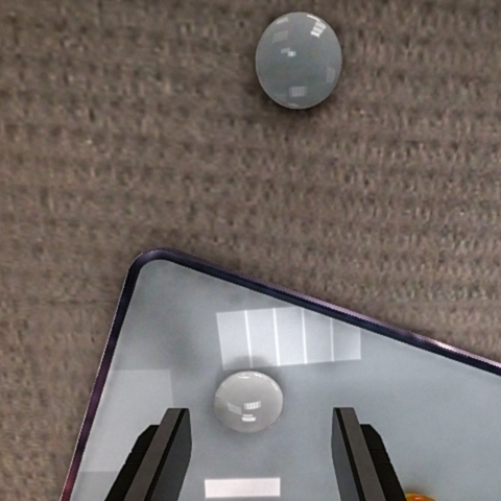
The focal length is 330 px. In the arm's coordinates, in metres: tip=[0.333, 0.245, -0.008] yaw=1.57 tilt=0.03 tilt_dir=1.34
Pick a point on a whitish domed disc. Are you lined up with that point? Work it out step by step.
Whitish domed disc: pixel (242, 395)
Spot straight below the gripper: (261, 400)
Error right in the image ≈ -0.008 m
Error up in the image ≈ 0.003 m
Image right, in the arm's axes = (cos(yaw), sin(yaw)) = (cos(1.57), sin(1.57)) = (0.001, 1.000)
Image up, in the arm's axes = (-sin(yaw), cos(yaw)) = (-1.000, 0.001)
Move = error right × image right + error up × image up = -0.008 × (0.001, 1.000) + 0.003 × (-1.000, 0.001) = (-0.003, -0.008) m
Goal = tip + move = (0.333, 0.245) + (-0.003, -0.008) = (0.330, 0.237) m
Length of the move = √((-0.003)² + (-0.008)²) = 0.009 m
Lined up (within 0.02 m)? 0.009 < 0.02, so yes
